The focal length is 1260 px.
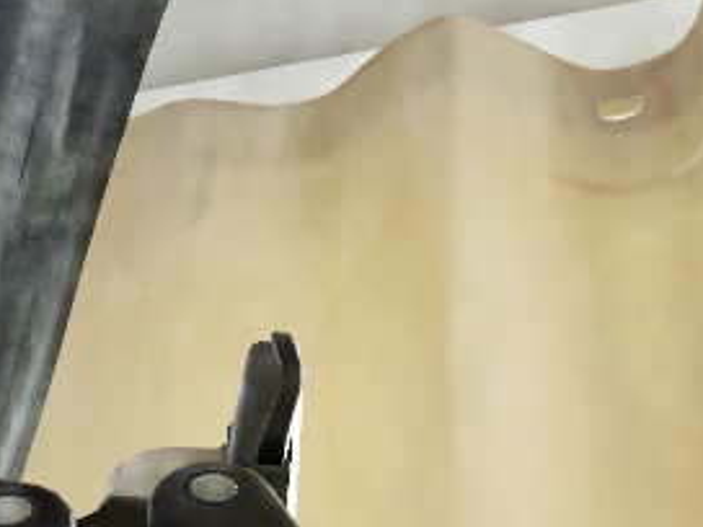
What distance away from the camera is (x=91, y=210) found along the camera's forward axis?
89.3cm

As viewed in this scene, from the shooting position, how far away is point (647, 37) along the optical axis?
1.291 meters

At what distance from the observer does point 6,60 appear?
850 millimetres

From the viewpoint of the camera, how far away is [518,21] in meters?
1.402

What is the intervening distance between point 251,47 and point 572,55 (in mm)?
397

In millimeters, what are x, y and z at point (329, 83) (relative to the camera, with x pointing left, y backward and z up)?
(24, -1390, 196)

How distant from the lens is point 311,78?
4.595 feet

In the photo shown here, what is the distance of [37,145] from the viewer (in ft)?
2.852

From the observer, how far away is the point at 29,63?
2.839 ft

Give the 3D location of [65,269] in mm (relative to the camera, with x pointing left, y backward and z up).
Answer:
(193, -855, -4)

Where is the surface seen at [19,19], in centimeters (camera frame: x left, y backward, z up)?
(22.6, -86.8, 16.6)

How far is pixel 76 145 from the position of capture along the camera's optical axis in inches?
34.72

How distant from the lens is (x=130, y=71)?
0.965m
